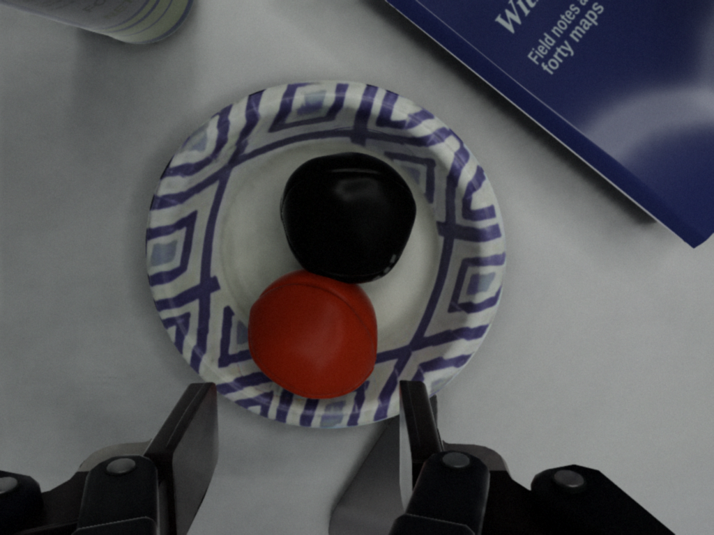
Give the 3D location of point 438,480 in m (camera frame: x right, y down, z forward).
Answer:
(0.014, 0.036, 0.107)

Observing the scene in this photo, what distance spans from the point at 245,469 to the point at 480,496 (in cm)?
25.0

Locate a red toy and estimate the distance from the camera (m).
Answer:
(300, 328), 0.252 m

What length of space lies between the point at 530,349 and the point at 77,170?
0.23 meters

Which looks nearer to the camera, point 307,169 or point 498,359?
point 307,169

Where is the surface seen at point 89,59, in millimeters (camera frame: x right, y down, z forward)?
(-119, -93, 283)

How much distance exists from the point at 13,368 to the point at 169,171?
0.475ft

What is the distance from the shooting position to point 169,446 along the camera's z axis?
0.404 feet

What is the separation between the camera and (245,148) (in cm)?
26.9

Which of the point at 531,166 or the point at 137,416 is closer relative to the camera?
the point at 531,166

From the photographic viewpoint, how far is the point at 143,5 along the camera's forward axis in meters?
0.23

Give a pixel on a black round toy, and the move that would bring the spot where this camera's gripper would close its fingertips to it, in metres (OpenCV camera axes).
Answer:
(348,221), offset (0.009, -0.056, 0.085)

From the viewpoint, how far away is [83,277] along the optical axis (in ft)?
1.01

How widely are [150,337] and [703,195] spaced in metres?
0.26

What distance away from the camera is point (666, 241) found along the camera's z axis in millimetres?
301

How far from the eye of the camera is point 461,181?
0.844 ft

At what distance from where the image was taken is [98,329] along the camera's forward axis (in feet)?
1.03

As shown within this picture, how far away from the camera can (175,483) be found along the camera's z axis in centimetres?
12.2

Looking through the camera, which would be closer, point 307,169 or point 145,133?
point 307,169
